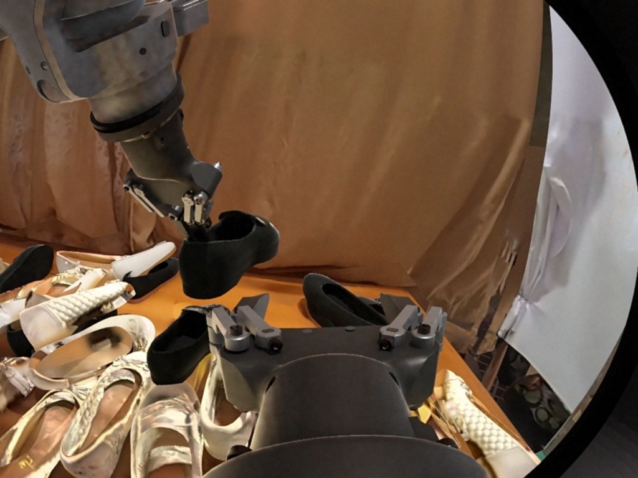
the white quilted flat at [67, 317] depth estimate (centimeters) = 31.7
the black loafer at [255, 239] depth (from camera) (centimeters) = 37.0
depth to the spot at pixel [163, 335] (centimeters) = 37.4
